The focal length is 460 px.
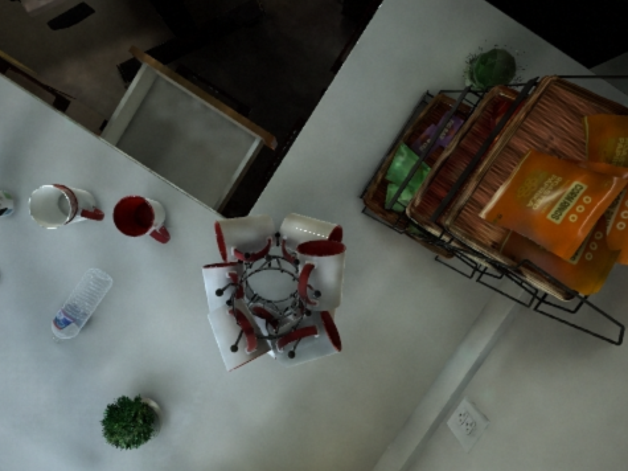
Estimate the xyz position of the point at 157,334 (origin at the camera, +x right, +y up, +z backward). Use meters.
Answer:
(-0.380, -0.239, -1.092)

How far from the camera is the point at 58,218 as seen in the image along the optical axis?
3.245 feet

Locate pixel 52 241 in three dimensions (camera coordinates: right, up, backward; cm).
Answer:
(-63.0, -1.5, -106.6)

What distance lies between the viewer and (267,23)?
1885mm

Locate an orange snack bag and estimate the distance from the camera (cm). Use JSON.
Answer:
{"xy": [545, 184], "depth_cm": 71.8}

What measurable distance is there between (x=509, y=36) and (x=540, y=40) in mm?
70

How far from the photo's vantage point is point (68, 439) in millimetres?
1102

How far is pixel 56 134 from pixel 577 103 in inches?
42.19

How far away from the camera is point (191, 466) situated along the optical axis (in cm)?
111.9

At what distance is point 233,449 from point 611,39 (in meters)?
1.369

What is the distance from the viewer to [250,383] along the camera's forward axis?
111.0 centimetres

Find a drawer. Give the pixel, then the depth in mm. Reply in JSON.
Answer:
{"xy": [200, 160], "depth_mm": 1232}

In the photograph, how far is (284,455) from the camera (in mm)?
1126

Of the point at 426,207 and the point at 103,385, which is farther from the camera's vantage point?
the point at 103,385

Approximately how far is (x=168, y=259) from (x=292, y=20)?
49.98 inches

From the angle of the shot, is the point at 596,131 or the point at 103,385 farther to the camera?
the point at 103,385

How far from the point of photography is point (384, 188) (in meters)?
1.064

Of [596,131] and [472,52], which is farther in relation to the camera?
[472,52]

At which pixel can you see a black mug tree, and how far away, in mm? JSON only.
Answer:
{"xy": [294, 327], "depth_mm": 790}

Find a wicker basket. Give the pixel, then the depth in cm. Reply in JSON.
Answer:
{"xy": [550, 130], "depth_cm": 76.9}

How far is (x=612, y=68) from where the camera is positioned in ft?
4.268
